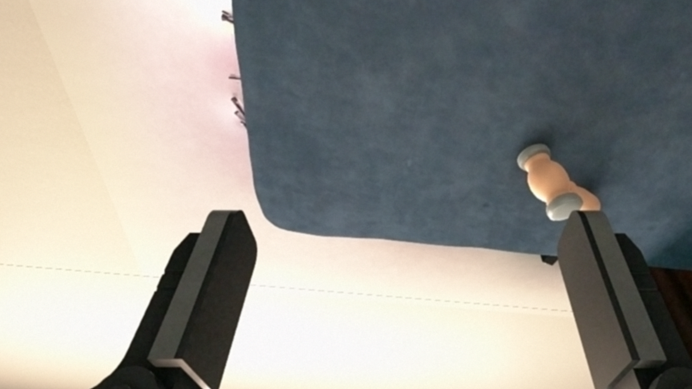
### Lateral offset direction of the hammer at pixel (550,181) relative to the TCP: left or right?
Right for the hammer at pixel (550,181).

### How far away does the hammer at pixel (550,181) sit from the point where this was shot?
38.2 centimetres.

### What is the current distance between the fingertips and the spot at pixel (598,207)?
Around 38.8 centimetres, I'd say.

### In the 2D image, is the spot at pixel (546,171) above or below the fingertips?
The spot at pixel (546,171) appears above the fingertips in the 2D image.

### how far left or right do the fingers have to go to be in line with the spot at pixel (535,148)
Approximately 12.2 centimetres to the right.

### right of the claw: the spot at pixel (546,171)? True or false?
true

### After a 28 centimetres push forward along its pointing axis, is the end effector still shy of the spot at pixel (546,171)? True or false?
false

